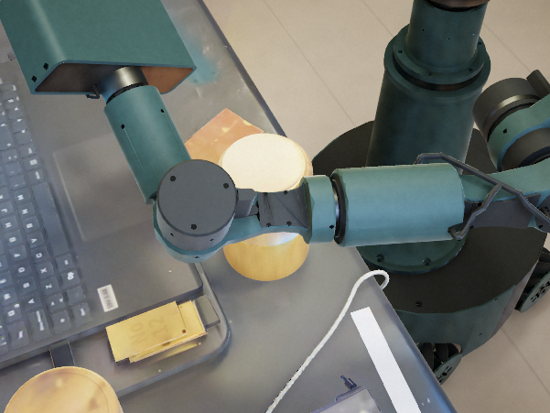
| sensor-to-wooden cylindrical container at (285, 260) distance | 28.5 in |
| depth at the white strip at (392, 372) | 27.2 in |
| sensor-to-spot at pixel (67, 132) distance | 32.5 in |
